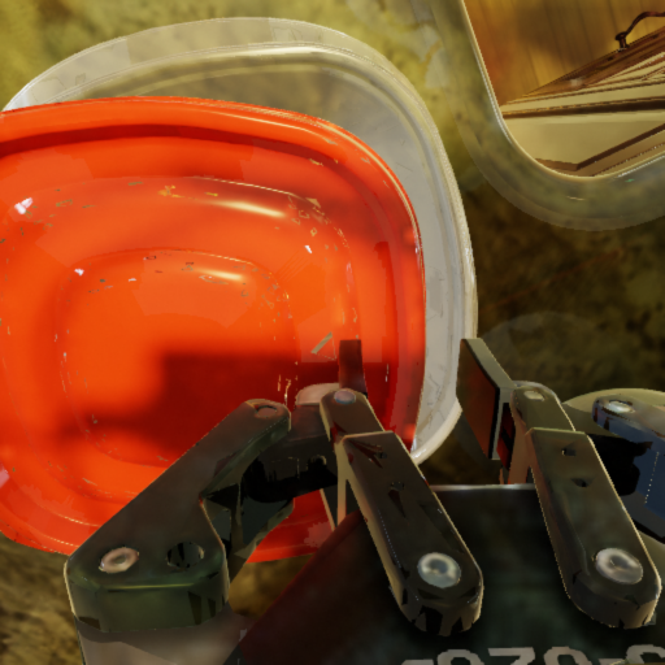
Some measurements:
**relative position of the spot at column 103, row 30 wrt fingertips in gripper coords
Reply in plain English.**
119 mm to the left, 112 mm up and 94 mm forward to reach the spot at column 103, row 30.

**Does the spot at column 522, row 348 lie on the left-hand or right-hand side of the gripper? Answer in a sentence.**
Pretty sure it's right.

**Sideways distance, fingertips to the spot at column 420, row 87? Tell me briefly.**
15 mm to the right.

